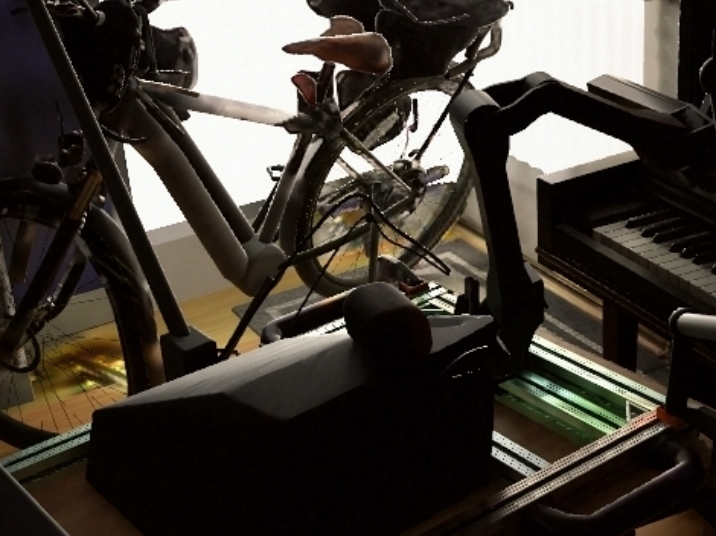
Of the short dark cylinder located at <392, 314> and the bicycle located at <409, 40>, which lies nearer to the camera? the short dark cylinder
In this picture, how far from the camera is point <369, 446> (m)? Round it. 1.4 m
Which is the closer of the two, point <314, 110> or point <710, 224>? point <710, 224>
